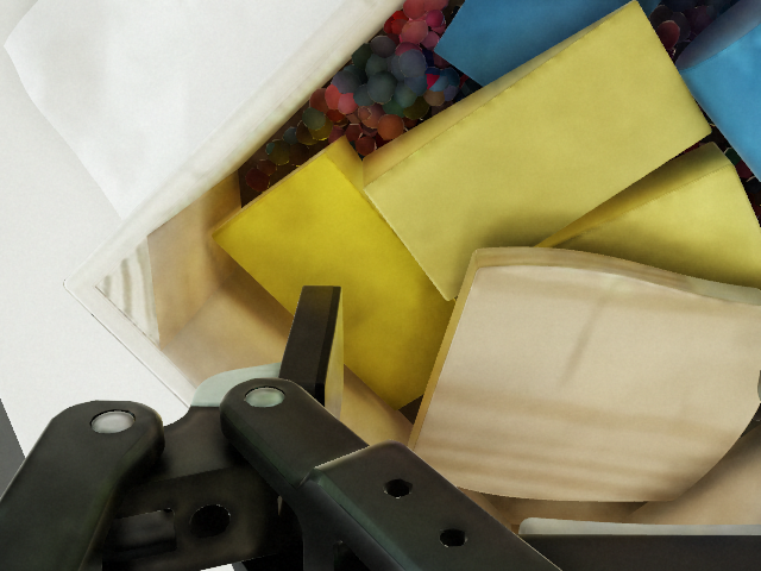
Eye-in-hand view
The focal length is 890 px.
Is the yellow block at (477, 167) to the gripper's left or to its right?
Left.
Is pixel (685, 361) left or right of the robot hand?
Right.
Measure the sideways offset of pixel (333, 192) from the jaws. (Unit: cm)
4.1 centimeters to the left.
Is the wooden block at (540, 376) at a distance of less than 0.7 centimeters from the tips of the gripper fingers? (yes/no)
No.
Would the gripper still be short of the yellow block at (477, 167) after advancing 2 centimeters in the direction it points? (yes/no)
No.
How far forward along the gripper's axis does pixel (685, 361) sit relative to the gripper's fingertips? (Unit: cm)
0.6 centimeters.
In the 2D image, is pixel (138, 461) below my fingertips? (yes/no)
Yes.
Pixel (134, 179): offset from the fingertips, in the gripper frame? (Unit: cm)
9.0 centimeters to the left / 1.3 centimeters up / 4.9 centimeters forward.
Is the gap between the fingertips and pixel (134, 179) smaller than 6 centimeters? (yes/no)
No.
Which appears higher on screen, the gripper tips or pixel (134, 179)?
Pixel (134, 179).
